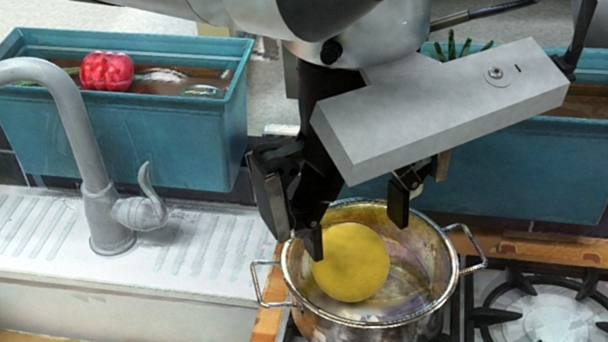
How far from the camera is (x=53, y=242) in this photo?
27.35 inches

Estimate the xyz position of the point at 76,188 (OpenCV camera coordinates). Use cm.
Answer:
(-24.6, 1.9, 75.3)

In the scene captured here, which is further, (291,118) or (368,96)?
(291,118)

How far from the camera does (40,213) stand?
728 mm

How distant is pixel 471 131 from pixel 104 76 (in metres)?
0.389

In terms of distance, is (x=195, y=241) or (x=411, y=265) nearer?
(x=411, y=265)

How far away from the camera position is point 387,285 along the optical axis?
58.8 centimetres

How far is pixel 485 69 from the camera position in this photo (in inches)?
14.96

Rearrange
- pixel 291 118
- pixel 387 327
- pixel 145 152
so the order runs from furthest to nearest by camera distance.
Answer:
pixel 291 118 > pixel 145 152 > pixel 387 327

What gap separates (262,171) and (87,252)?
312 millimetres

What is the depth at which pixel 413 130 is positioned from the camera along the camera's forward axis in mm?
353

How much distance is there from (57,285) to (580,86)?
1.685 feet

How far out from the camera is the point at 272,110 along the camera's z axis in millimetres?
1828

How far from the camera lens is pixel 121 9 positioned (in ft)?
7.588

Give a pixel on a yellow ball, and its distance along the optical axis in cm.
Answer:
(338, 271), 53.7 cm

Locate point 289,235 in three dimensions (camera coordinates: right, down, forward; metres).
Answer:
(-0.010, 0.043, 0.475)

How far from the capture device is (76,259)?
0.676 metres

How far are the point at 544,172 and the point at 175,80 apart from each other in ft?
1.124
